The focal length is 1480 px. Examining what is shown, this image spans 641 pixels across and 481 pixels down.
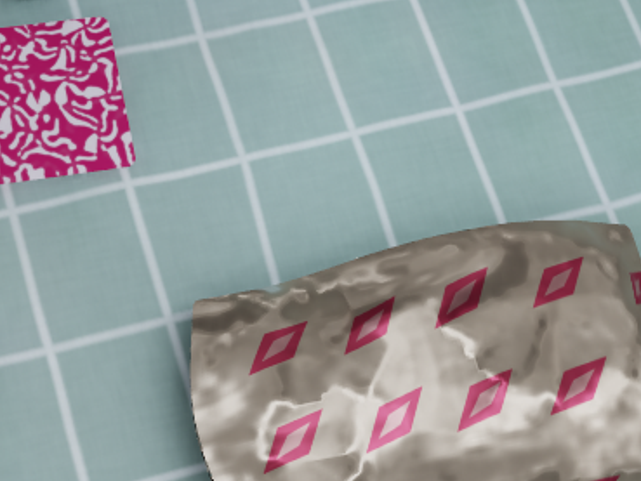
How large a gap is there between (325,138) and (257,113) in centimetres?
2.4

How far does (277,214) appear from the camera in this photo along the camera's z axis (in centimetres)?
48.0

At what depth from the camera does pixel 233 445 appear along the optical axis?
0.426 metres

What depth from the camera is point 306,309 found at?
44.7cm

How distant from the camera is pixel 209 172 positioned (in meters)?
0.482

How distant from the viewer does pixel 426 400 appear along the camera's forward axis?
431mm

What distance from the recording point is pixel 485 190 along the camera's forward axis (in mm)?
497

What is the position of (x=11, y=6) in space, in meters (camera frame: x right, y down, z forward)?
(-0.104, -0.079, 0.491)

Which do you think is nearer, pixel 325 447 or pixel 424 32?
pixel 325 447

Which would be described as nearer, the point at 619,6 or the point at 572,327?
the point at 572,327

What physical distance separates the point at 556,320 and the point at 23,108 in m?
0.183

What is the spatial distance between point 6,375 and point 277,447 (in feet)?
0.288

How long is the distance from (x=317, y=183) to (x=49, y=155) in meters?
0.088

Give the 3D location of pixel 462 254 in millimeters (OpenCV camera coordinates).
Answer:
(43, 4, 451)

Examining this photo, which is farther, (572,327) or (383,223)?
(383,223)

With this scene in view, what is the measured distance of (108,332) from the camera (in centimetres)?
45.6

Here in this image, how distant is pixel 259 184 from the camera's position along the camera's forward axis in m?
0.483

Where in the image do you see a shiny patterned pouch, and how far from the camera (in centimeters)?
(388, 384), 43.1 centimeters
